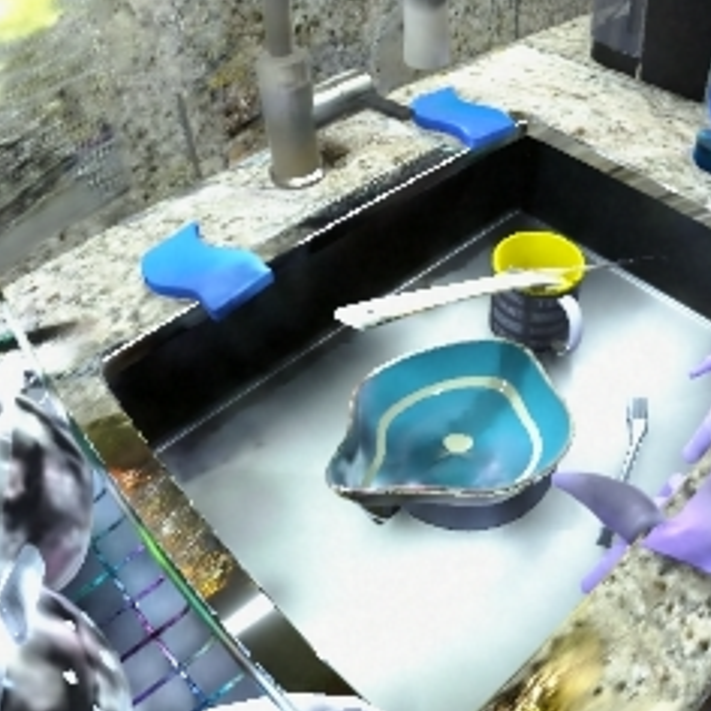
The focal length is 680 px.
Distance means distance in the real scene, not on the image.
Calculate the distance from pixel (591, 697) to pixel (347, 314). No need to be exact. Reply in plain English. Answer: Somewhere around 11in.
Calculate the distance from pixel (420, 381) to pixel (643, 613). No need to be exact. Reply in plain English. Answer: Somewhere around 12in.
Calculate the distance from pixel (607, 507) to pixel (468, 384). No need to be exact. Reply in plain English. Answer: Somewhere around 9in.
